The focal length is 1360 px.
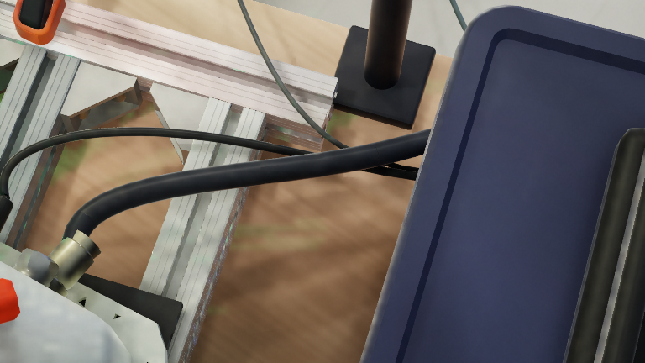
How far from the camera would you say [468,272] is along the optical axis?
0.66 meters

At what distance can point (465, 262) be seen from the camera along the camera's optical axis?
662mm

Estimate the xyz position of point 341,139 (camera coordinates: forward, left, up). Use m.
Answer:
(0.892, -0.012, 0.027)

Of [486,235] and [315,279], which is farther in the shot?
[315,279]

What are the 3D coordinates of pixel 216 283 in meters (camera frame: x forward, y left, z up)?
(0.851, 0.067, -0.064)

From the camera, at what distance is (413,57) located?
89.9 cm

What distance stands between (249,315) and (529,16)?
26.9 cm

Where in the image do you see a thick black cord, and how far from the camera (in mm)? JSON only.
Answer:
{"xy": [210, 176], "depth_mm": 802}

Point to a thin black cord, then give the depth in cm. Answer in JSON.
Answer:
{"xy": [179, 133], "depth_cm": 82.2}

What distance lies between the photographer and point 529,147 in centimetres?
68.5

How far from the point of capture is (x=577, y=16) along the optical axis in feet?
6.03

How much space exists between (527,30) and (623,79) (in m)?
0.06

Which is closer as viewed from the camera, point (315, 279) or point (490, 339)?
point (490, 339)

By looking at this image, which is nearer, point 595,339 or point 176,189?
point 595,339

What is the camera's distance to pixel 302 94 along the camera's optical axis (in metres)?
0.87

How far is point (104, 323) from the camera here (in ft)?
2.45

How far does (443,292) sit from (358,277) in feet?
0.67

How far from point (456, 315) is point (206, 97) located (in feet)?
0.91

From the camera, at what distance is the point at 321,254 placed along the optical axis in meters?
0.86
